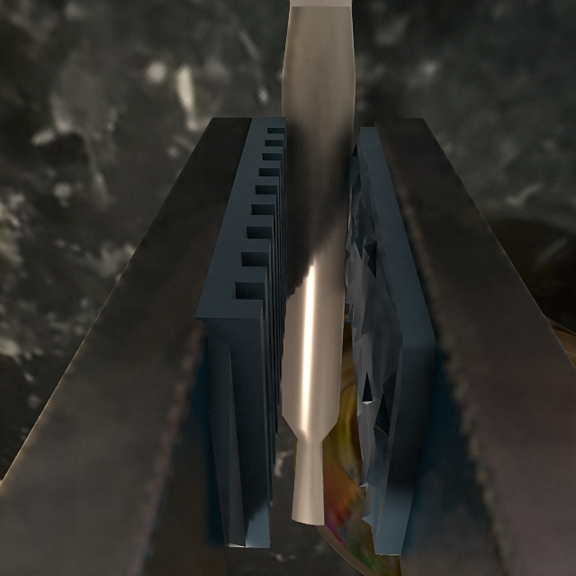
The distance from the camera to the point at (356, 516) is 5.8 in.
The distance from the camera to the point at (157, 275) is 1.6 in.
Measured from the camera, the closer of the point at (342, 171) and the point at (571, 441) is the point at (571, 441).
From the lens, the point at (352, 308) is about 2.7 in away.
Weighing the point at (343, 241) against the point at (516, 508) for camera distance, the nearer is the point at (516, 508).
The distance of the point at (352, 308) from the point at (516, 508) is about 1.8 in.
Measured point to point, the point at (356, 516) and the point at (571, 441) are 5.2 in apart.
